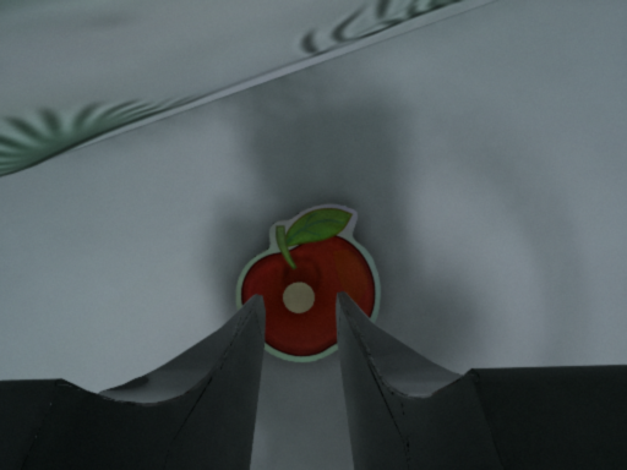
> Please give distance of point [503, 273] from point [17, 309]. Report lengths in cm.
21.5 centimeters.
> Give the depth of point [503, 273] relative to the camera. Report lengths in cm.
18.1 centimeters.
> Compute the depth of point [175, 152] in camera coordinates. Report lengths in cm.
16.9 centimeters.
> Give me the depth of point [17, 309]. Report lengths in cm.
17.8 centimeters.
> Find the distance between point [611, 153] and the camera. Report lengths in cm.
17.4 centimeters.
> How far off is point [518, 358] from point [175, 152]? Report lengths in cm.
17.9 centimeters.
